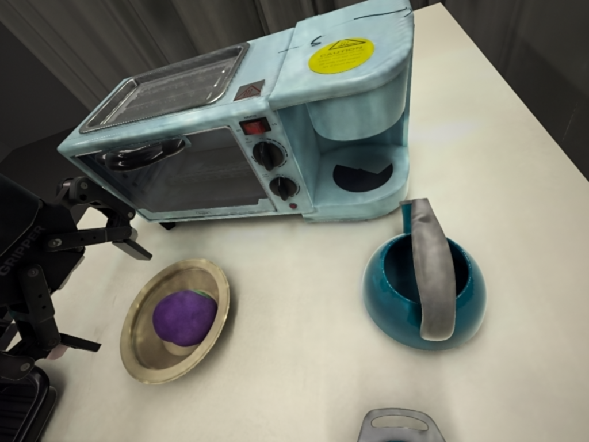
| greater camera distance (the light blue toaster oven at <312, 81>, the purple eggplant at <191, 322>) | the purple eggplant |
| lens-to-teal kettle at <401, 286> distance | 0.311 metres |
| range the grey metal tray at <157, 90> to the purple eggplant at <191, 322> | 0.331 metres |
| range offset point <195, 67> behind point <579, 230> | 0.100 metres |
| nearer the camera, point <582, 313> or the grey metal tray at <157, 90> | point <582, 313> |
